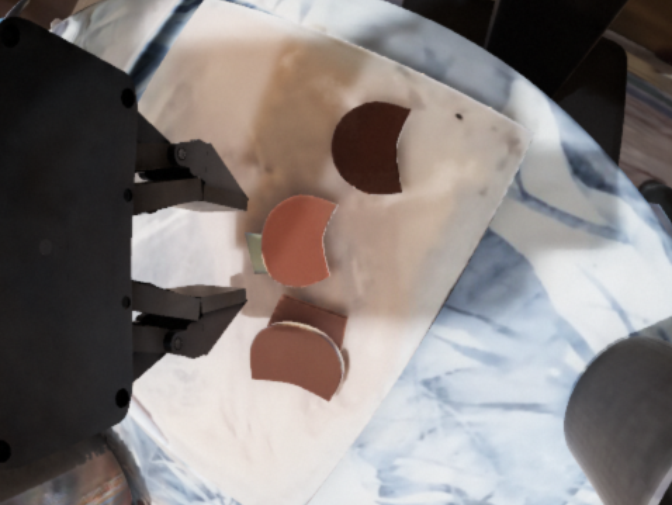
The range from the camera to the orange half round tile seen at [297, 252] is 17.4 centimetres.
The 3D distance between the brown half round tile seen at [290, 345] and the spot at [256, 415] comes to 5.3 centimetres.
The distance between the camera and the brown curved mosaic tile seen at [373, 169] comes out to 16.7 centimetres.
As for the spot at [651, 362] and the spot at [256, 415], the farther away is the spot at [256, 415].
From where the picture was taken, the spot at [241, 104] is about 18.8 centimetres away.
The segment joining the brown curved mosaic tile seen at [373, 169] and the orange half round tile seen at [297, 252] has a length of 5.3 centimetres.
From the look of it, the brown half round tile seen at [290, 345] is 17.3 centimetres from the camera.
